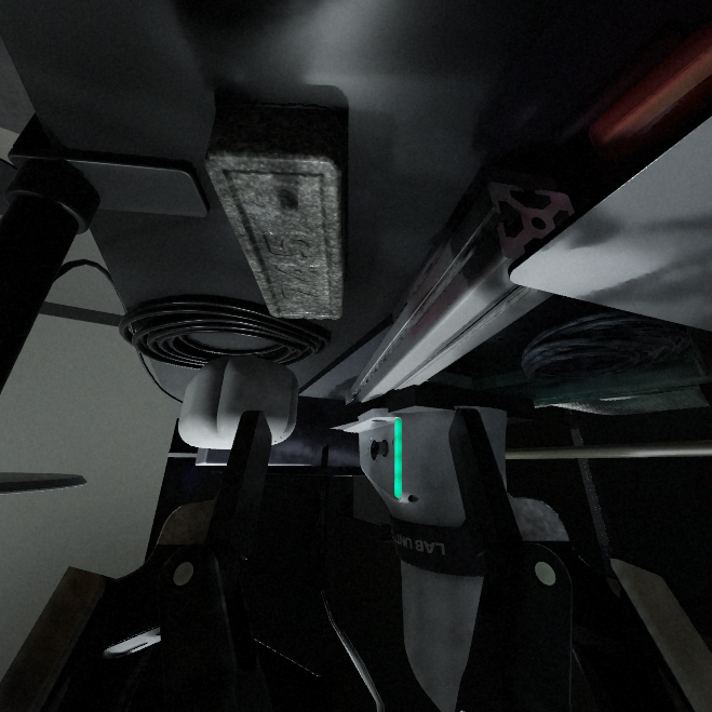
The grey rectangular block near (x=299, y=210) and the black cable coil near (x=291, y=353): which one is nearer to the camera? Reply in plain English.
The grey rectangular block is closest.
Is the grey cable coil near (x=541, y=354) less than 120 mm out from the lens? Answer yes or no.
No
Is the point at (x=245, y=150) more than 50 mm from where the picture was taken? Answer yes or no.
Yes
